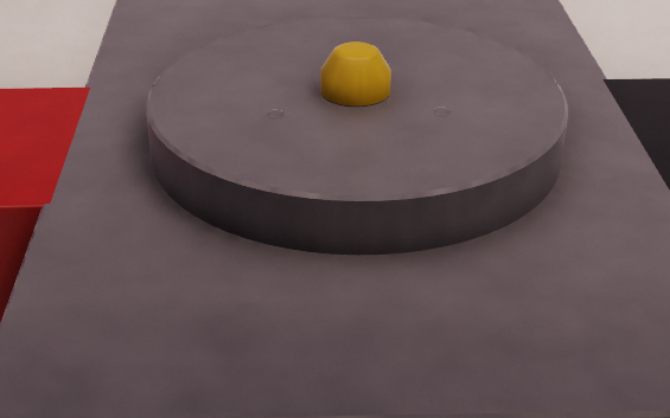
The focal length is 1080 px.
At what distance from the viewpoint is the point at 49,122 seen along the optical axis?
10.0 cm

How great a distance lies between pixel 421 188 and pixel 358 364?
16 mm

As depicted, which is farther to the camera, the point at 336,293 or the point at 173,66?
the point at 173,66

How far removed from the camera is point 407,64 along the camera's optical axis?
3.90 inches

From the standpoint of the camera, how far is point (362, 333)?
0.073 meters

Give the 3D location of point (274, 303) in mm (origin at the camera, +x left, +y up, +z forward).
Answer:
(4, -7, 76)

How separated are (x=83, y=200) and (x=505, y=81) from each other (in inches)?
1.49

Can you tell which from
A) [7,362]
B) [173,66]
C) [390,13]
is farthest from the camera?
[390,13]

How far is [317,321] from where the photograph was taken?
0.244 feet

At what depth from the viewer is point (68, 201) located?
0.088 metres

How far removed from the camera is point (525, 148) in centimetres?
8.5

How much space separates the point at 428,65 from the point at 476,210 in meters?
0.021

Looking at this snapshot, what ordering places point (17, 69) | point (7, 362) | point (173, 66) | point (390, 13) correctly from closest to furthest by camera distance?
point (7, 362) → point (173, 66) → point (390, 13) → point (17, 69)

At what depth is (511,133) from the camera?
8.8 centimetres

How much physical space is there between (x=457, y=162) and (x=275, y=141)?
0.047 feet

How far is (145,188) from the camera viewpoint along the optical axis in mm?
90

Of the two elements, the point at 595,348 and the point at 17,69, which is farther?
the point at 17,69

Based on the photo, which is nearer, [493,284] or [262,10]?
[493,284]

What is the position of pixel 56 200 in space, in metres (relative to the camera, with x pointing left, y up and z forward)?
(0.023, 0.001, 0.088)

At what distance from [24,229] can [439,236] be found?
0.111ft

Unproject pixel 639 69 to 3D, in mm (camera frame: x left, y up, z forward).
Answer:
(-45, 21, 164)

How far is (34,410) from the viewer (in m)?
0.066
